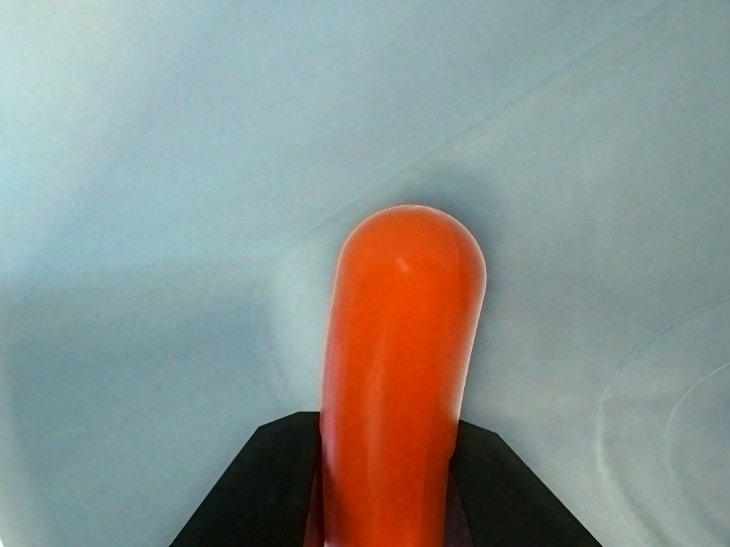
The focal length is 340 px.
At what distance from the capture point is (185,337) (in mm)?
80

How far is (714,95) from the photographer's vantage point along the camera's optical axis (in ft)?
0.159

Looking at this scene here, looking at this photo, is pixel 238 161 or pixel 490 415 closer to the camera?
pixel 238 161

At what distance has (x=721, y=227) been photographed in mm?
51

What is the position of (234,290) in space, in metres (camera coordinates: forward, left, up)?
(0.087, 0.034, -0.005)

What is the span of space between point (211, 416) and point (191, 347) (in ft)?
0.058

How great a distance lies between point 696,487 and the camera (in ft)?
0.199

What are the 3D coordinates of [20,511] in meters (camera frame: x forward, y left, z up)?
(0.056, 0.057, -0.039)

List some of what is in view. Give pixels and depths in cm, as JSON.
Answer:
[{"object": "orange red toy sausage", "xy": [396, 454], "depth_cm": 5.2}]

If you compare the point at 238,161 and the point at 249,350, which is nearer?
the point at 238,161

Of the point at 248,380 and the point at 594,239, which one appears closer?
the point at 594,239

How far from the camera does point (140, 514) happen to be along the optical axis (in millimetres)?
66

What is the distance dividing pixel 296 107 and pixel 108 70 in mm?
16

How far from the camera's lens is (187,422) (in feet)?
0.256

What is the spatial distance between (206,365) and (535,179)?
0.085 metres

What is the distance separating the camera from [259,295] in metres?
0.096

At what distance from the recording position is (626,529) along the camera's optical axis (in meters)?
0.065
